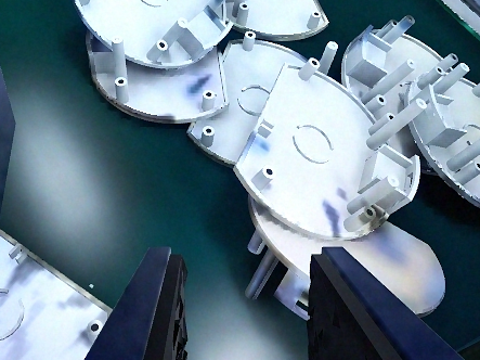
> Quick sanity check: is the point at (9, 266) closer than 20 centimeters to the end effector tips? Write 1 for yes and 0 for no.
1
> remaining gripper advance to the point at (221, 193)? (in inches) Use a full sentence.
In the pointing direction, the distance still to close between the jaws and the point at (221, 193) is 5.9 inches.
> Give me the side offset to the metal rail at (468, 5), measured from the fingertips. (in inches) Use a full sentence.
Relative to the jaws, the side-to-side position of the metal rail at (468, 5) is 6.3 inches to the right.
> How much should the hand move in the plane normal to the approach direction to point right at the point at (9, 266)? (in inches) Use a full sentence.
To line the gripper up with the point at (9, 266) in its own frame, it should move 3.3 inches to the left and 1.0 inches down.
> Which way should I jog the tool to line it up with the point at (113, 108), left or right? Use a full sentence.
The point at (113, 108) lies to the gripper's left.
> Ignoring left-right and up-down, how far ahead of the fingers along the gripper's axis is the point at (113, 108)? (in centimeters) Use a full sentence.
For the fingertips to be even with the point at (113, 108), the arm must advance 17.4 centimeters.
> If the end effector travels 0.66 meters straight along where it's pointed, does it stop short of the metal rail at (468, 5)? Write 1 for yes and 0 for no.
0
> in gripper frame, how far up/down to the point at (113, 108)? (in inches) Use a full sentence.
The TCP, moving up or down in the gripper's own frame to center on the point at (113, 108), needs to go 1.3 inches up.
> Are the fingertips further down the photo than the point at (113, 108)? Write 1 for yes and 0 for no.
1.
